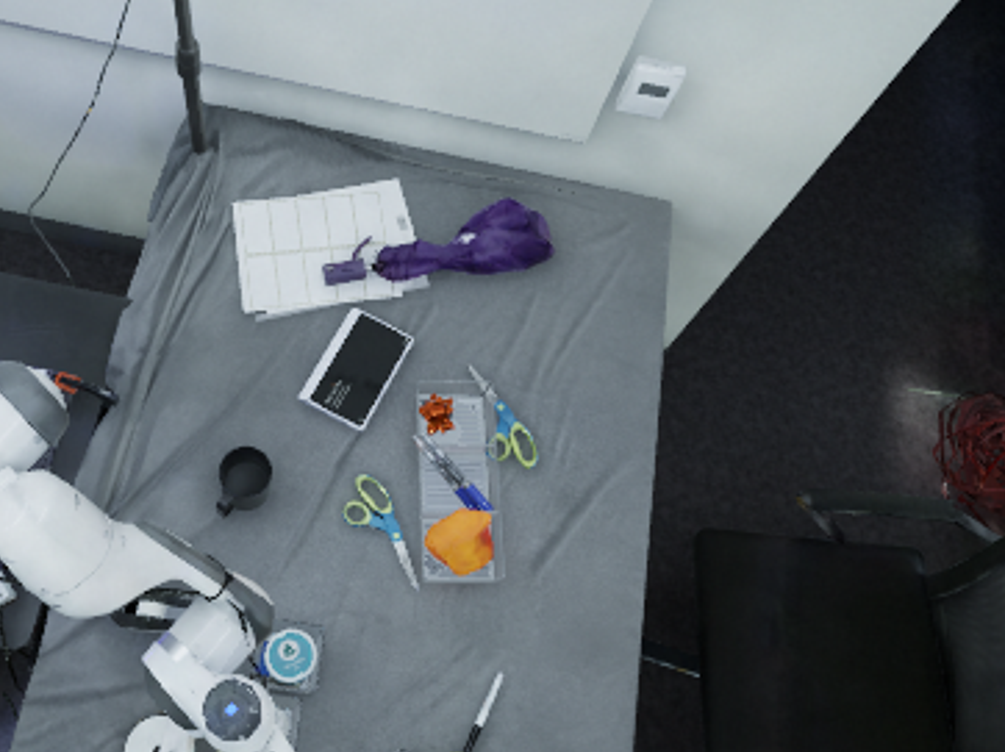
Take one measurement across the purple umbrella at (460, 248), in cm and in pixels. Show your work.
Real span ≈ 39.8 cm
Edge pixels: (331, 285), (549, 224)
Span in the image = √((549 − 331)² + (285 − 224)²) = 226 px
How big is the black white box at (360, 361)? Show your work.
Real span ≈ 19.3 cm
Edge pixels: (329, 415), (383, 322)
Span in the image = √((383 − 329)² + (415 − 322)²) = 108 px
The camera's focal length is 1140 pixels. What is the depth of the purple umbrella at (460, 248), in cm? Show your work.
Depth = focal length × real span ÷ span in the image = 1140 × 39.8 ÷ 226 = 200.8 cm
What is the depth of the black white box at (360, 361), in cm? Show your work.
Depth = focal length × real span ÷ span in the image = 1140 × 19.3 ÷ 108 = 203.7 cm
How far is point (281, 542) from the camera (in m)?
1.825
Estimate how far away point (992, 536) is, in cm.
206.6
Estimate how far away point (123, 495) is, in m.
1.827
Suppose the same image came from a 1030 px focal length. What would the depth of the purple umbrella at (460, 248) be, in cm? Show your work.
Depth = focal length × real span ÷ span in the image = 1030 × 39.8 ÷ 226 = 181.4 cm
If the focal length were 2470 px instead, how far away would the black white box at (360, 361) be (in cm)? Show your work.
Depth = focal length × real span ÷ span in the image = 2470 × 19.3 ÷ 108 = 441.4 cm
